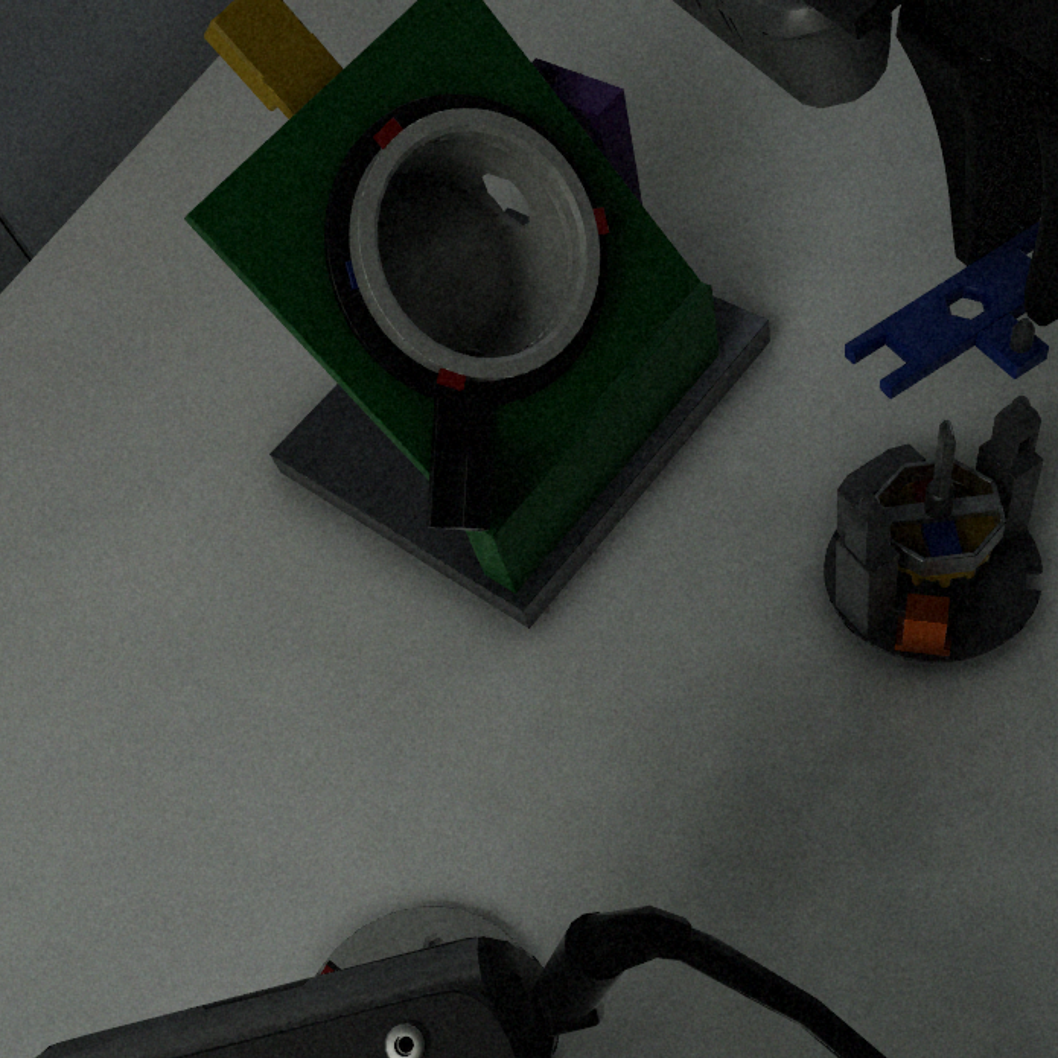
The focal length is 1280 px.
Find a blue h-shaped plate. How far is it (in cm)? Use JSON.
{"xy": [988, 277], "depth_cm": 32.1}
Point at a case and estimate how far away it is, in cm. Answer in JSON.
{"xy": [493, 279], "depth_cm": 43.3}
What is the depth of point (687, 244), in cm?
50.2
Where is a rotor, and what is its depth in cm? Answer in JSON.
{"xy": [926, 530], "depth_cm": 37.7}
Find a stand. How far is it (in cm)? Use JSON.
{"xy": [649, 321], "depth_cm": 41.8}
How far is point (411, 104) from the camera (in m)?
0.38
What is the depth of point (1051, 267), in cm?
29.4
